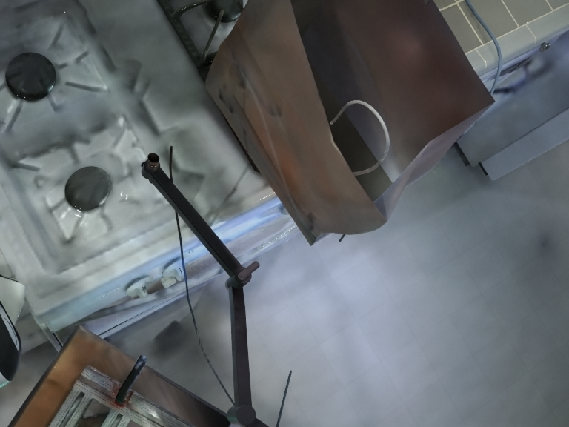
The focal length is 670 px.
What's the camera depth reading for the burner cap located at (28,75)? Roughly is fine. Answer in a sentence. -> It's 1.2 meters away.
Need depth of the point at (366,342) from the camera. Roughly is fine. Answer in a sentence. -> It's 2.2 meters away.
Is the camera more than 2 meters away from the grate located at (172,16)? -> No.
what depth is the stove knob located at (141,288) at
Roughly is fine. Answer in a sentence. -> I'd estimate 1.2 meters.
